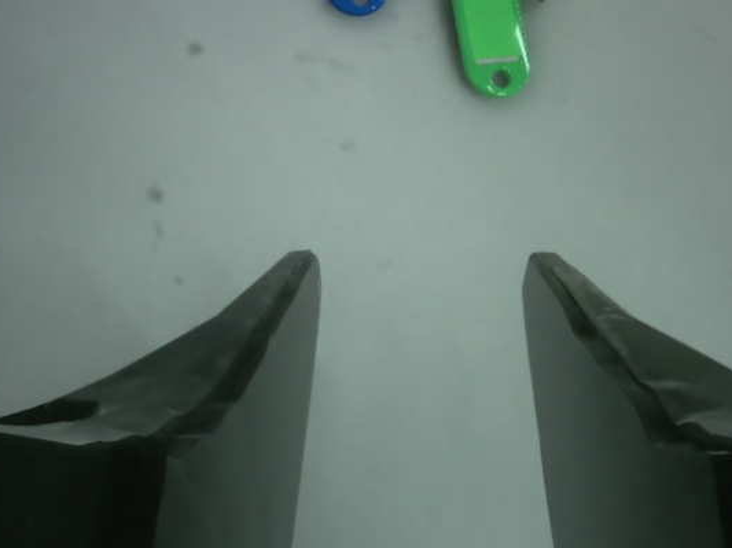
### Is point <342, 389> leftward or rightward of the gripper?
left

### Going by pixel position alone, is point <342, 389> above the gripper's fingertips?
no

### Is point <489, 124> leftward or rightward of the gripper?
right

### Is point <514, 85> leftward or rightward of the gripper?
right

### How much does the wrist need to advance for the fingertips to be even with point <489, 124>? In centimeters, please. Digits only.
9.8

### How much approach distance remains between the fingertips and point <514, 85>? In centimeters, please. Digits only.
10.8

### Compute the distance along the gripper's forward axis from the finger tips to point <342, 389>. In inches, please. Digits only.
0.7

